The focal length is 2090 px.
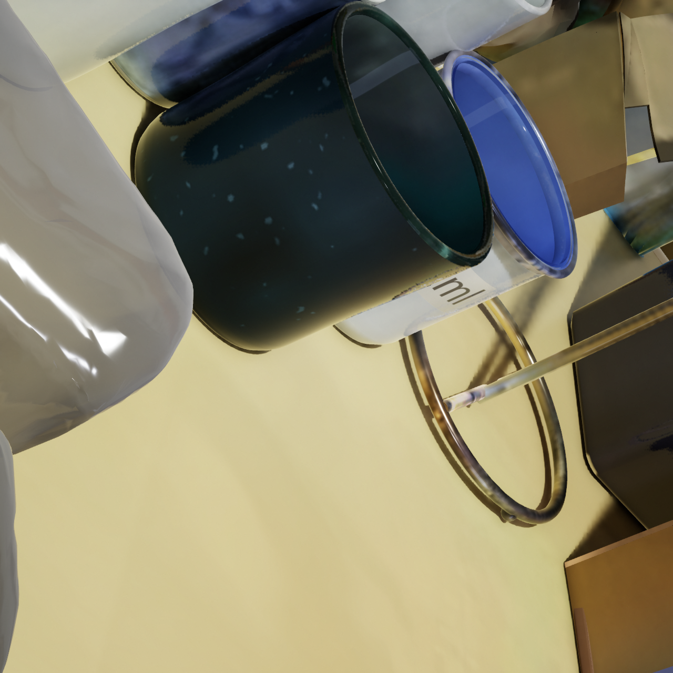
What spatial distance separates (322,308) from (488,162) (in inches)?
6.69

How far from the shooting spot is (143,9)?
2.209 feet

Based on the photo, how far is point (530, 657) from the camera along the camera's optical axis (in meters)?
0.879

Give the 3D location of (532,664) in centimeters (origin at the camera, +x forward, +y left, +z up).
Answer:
(87.8, -8.2, -13.8)

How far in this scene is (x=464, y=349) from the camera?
95.4 centimetres

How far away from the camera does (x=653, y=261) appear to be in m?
1.278

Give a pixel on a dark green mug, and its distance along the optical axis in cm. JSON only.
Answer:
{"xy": [362, 193], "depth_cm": 70.2}

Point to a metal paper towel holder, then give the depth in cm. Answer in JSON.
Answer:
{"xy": [512, 380], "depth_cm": 91.4}

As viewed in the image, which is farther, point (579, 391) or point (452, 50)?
point (579, 391)

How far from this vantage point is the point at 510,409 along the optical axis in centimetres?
97.3

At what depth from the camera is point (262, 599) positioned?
27.82 inches

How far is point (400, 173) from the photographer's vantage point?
2.610 feet

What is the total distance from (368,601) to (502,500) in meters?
0.140

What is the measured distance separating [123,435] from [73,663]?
9.6 cm

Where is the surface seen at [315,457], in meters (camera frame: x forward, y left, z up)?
(0.782, 0.008, -0.045)

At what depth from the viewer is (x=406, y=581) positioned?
80.6cm

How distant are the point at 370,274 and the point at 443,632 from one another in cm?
16.7

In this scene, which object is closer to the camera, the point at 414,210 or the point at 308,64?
the point at 308,64

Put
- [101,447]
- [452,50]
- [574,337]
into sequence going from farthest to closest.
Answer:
[574,337]
[452,50]
[101,447]
